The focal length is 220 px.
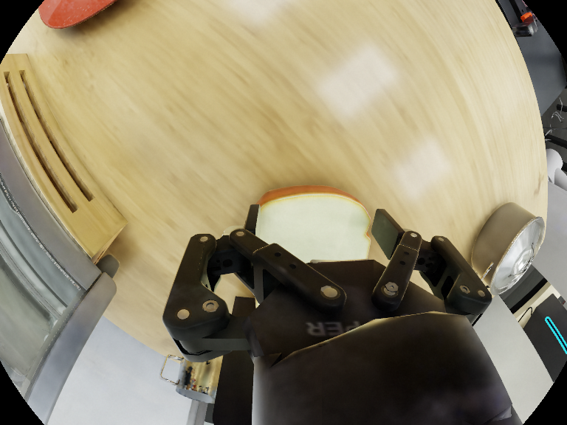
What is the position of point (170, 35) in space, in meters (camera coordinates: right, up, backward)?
(-0.090, 0.141, -0.119)

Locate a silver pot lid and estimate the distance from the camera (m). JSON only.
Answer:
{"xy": [511, 268], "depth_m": 0.160}

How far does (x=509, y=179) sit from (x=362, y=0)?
0.266 metres

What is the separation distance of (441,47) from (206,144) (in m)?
0.225

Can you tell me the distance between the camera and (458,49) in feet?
0.383

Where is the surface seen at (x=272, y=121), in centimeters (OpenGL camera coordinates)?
(-0.8, 6.8, -15.5)

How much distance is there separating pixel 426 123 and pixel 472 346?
182mm

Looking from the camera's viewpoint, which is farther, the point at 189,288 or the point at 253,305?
the point at 253,305

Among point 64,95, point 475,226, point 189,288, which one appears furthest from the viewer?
point 475,226

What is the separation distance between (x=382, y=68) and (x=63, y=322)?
307mm

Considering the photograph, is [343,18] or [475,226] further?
[475,226]

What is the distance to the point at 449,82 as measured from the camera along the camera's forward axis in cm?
13.3

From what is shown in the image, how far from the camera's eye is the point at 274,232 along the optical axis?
0.169 m

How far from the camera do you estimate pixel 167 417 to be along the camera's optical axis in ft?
1.109

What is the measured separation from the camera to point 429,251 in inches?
4.29

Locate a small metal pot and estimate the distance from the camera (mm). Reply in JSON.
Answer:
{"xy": [486, 265], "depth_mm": 181}

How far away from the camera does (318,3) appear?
11.2 cm

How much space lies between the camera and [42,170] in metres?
0.110

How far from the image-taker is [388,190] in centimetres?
18.1
